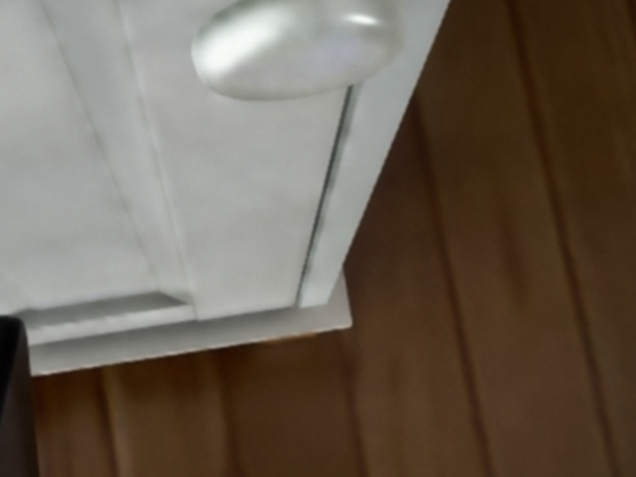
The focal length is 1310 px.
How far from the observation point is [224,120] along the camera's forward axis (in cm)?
26.4

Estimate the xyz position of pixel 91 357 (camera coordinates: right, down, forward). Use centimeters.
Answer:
(-9.2, 4.9, 52.6)

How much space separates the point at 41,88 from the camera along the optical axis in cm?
24.8

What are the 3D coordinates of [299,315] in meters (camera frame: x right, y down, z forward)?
(-0.008, 0.032, 0.534)

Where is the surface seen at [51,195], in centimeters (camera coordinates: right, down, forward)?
(-6.7, -1.1, 32.7)

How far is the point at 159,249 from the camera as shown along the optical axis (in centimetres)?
39.5

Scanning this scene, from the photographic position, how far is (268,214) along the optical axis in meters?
0.36

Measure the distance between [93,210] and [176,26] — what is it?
0.482 ft

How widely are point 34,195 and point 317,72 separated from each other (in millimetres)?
175

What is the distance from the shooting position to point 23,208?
13.17 inches

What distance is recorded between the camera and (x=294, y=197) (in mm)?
341

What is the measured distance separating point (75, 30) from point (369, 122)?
0.08 m

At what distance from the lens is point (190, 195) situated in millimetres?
320

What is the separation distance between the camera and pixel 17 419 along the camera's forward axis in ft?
0.28

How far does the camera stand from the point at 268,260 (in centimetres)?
42.3
